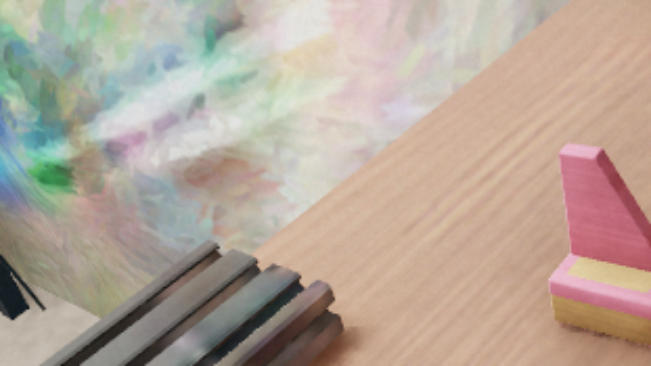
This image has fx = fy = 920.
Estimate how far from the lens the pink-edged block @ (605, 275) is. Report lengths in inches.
9.9
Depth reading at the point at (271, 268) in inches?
11.5
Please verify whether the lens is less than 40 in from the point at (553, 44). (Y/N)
Y
